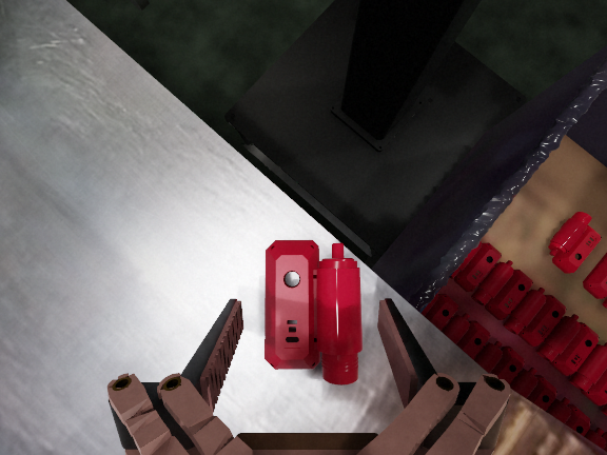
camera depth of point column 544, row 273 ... 494 mm.
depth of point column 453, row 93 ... 726 mm.
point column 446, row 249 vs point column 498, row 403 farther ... Point column 446, row 249.
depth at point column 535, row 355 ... 481 mm.
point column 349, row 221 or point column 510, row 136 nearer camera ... Point column 510, row 136.
